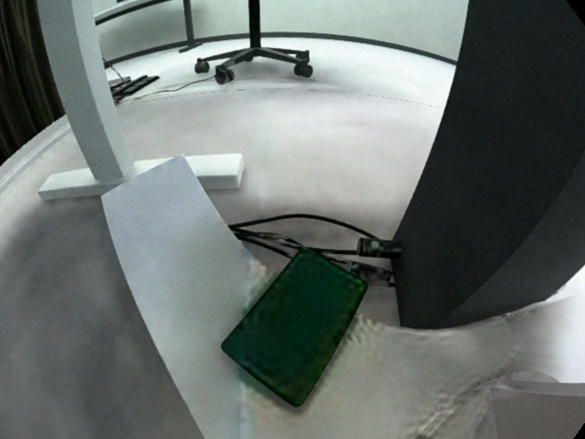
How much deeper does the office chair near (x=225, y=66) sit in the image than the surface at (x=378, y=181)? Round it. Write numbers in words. Forty-one centimetres.
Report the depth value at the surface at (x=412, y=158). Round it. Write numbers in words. Fifty centimetres.
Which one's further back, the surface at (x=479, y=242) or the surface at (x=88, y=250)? The surface at (x=88, y=250).
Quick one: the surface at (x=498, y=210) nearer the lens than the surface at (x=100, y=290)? Yep.
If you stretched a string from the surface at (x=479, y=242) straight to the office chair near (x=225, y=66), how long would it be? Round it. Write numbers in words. One hundred two centimetres.
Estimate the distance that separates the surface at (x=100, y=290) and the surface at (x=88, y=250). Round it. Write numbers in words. Nine centimetres.
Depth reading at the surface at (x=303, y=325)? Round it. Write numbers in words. Fifteen centimetres.
